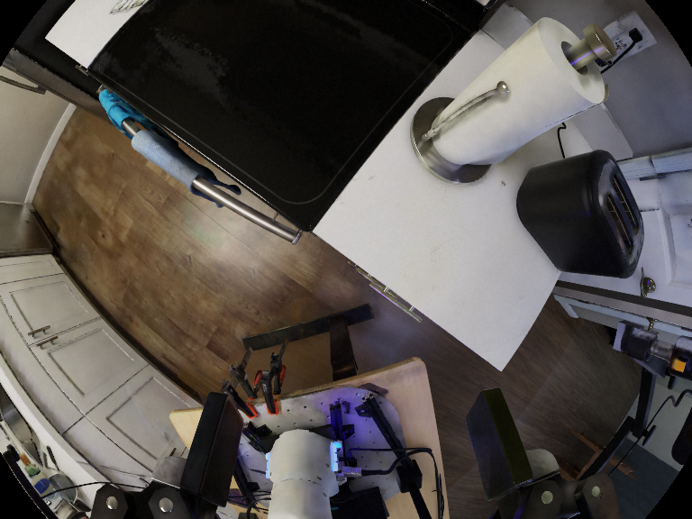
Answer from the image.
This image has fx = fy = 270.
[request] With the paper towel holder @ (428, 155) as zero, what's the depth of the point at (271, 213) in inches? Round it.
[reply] 35
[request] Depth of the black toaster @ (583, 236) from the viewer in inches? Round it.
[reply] 13
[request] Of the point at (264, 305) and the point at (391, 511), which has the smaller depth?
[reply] point at (391, 511)
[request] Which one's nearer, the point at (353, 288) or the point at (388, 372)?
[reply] point at (388, 372)
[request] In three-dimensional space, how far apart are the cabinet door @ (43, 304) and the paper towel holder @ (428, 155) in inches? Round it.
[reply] 72
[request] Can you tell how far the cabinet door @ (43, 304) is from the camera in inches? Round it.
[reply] 31
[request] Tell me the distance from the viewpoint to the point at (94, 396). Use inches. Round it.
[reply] 28
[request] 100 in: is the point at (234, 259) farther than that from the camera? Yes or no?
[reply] no
